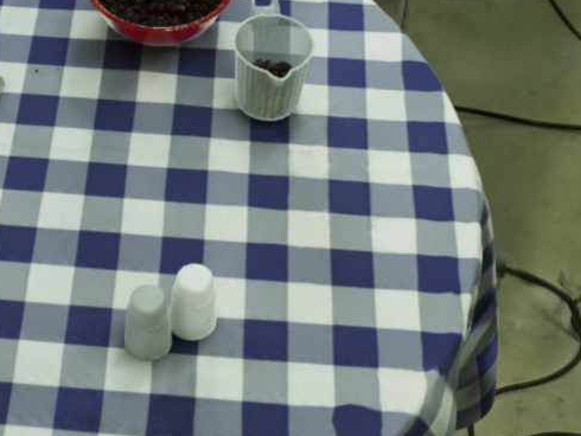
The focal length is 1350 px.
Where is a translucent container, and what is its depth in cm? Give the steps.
Location: (261, 43)
Edges: (251, 117), (282, 15)
Size in the image = sqrt((282 - 251)**2 + (117 - 15)**2) = 107 px
Actual size ~ 11.0 cm
Depth = focal length * actual size / size in the image = 1350 * 11.0 / 107 = 138.8 cm
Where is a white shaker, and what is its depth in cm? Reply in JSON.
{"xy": [190, 292], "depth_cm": 118.6}
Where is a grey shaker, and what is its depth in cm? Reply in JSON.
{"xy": [147, 338], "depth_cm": 119.1}
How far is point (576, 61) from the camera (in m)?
2.532
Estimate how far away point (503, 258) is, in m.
2.229
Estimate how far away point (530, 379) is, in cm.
208.1
